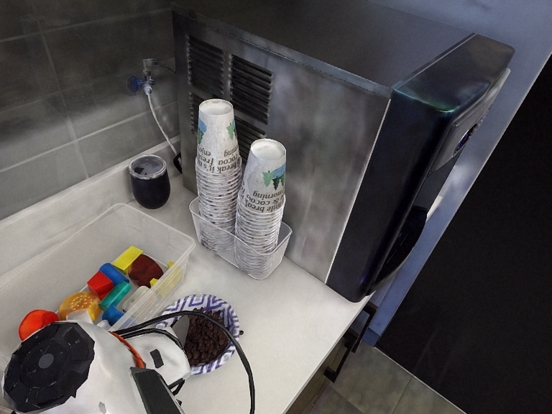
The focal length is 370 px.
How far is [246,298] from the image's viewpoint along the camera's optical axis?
76.3 cm

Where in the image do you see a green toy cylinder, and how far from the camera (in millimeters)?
[107,303], 693 millimeters

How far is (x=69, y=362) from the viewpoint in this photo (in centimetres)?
28.7

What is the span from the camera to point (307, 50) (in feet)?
1.884

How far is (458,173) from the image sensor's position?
1001 millimetres

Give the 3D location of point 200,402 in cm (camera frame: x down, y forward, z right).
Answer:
(32.2, 61.3, -12.3)

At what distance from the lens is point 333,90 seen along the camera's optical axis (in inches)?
22.11

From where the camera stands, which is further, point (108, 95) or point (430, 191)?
point (430, 191)

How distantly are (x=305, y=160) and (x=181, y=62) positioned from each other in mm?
332

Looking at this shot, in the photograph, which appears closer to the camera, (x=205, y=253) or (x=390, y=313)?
(x=205, y=253)

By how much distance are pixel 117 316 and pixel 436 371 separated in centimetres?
142.1

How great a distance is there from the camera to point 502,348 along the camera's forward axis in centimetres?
169.3

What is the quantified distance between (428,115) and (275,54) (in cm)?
25.8

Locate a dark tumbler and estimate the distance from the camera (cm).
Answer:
[149, 192], 85.7 cm

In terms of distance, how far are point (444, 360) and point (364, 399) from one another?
42.5cm

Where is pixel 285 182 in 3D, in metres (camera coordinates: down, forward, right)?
(-0.048, 0.727, 0.019)

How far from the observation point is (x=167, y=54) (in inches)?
32.39

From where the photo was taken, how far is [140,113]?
33.17 inches
